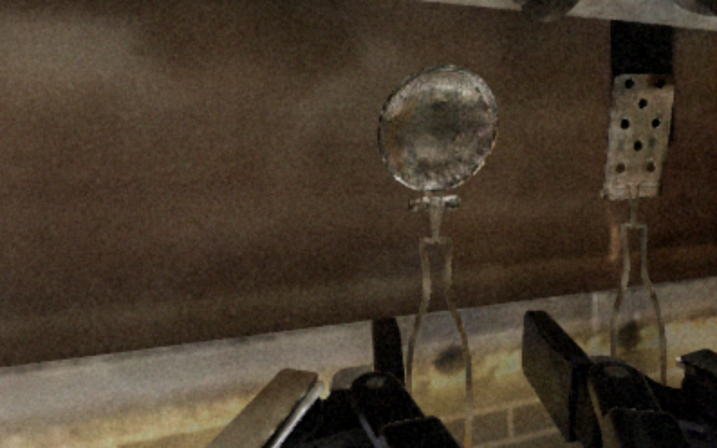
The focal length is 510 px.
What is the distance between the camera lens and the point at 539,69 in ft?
0.877

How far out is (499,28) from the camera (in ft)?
0.849

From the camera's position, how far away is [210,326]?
21.7 cm

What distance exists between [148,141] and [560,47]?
0.211 meters

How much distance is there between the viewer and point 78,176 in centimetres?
20.0

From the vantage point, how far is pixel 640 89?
20.8 centimetres

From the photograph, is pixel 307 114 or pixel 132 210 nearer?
pixel 132 210

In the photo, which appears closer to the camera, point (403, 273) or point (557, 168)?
point (403, 273)

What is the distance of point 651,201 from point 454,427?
0.177m

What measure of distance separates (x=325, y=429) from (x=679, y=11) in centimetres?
28.8

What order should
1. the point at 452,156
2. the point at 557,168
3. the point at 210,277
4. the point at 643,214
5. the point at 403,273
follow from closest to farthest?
1. the point at 452,156
2. the point at 210,277
3. the point at 403,273
4. the point at 557,168
5. the point at 643,214

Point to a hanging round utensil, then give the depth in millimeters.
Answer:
(421,118), 184 millimeters

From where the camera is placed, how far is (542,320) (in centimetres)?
15.1

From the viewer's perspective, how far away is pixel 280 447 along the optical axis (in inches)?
3.91

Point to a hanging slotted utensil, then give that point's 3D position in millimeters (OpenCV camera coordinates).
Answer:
(629, 183), at (115, -17, 216)

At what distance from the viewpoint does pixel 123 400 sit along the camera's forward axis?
185mm

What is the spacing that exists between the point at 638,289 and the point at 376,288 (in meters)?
0.137

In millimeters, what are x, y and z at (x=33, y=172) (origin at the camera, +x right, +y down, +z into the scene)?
(-122, -19, 195)

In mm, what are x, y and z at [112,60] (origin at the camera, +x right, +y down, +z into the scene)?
(-96, -64, 203)
